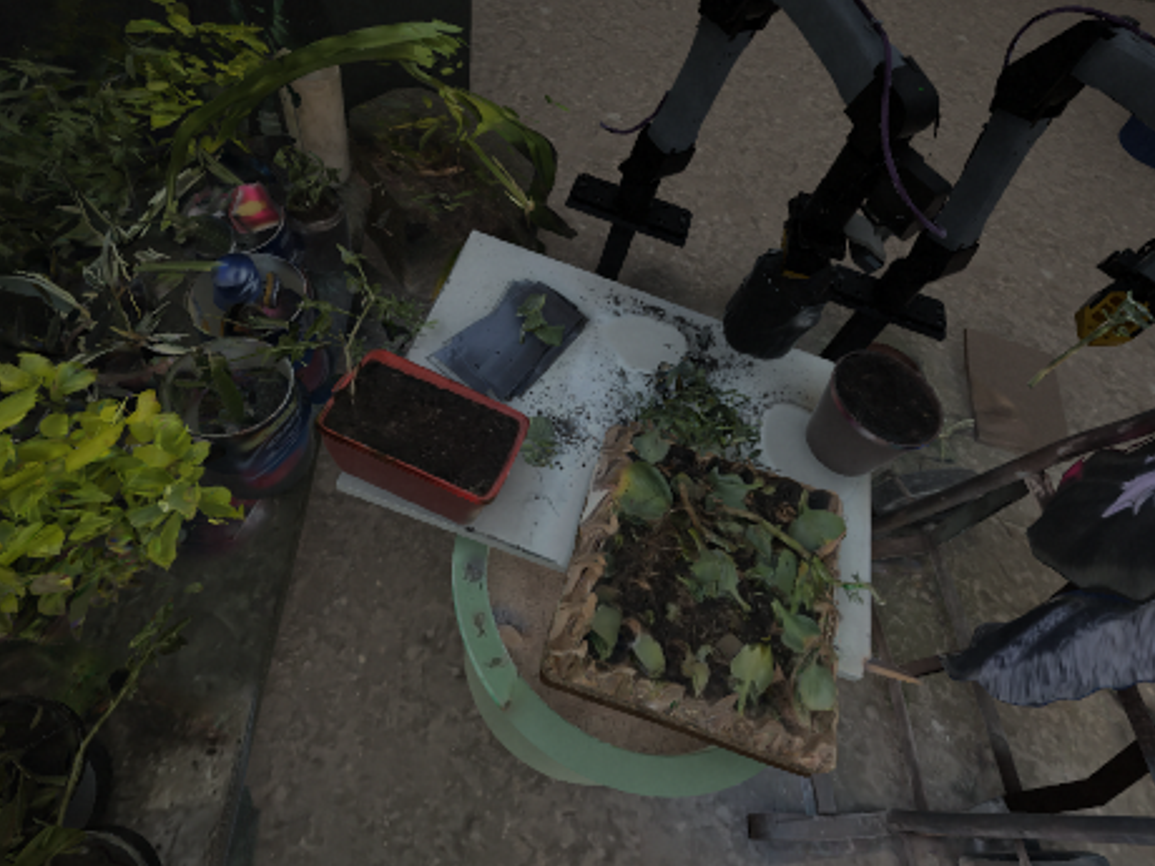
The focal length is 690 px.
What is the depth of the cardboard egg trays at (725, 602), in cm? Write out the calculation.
Actual span ≈ 29.8 cm
Edges: (572, 551), (833, 638)
Span in the image = √((833 − 572)² + (638 − 551)²) = 275 px
Depth = focal length × actual span / span in the image = 690 × 29.8 / 275 = 74.8 cm
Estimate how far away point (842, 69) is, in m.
0.753
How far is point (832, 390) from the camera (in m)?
0.878
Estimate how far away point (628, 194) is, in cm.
110.7
